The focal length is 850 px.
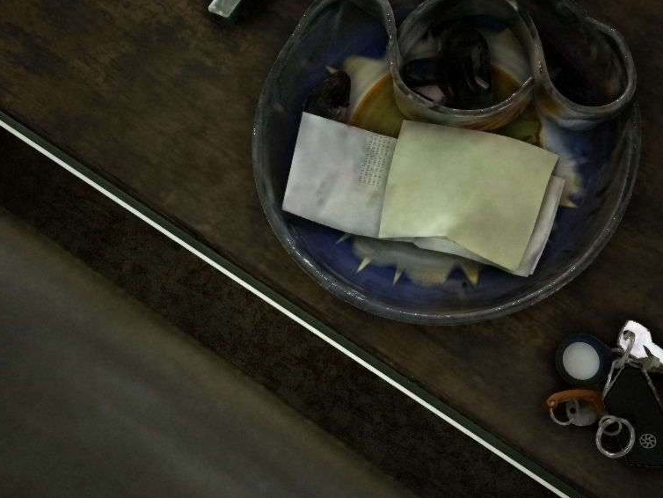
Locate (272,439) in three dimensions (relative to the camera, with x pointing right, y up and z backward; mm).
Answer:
(-67, -214, -954)

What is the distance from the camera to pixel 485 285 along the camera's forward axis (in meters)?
0.601

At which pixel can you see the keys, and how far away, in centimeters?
[648, 439], 56.5 centimeters

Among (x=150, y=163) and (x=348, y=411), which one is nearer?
(x=150, y=163)

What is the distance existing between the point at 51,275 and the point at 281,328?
1.444 ft

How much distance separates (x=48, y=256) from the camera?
1273 mm

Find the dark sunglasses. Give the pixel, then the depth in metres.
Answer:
(472, 70), 0.644 metres

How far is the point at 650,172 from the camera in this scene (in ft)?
2.038

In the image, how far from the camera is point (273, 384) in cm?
140.0

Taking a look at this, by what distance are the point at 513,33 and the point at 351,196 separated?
0.175 metres

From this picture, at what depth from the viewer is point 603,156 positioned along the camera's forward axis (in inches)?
23.83

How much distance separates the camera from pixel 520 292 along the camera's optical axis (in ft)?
1.912

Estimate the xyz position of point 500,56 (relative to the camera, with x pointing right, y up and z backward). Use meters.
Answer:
(0.129, 0.146, -0.645)

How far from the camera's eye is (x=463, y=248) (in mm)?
599

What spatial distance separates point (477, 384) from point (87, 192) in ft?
3.569

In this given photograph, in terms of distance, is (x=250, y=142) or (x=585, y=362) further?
(x=250, y=142)

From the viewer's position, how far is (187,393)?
88.9cm

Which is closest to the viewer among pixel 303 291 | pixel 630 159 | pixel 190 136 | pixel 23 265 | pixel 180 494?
pixel 180 494

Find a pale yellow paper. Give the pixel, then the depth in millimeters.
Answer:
(500, 179), 614 millimeters

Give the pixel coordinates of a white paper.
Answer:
[340,155]

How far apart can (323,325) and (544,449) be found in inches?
27.87
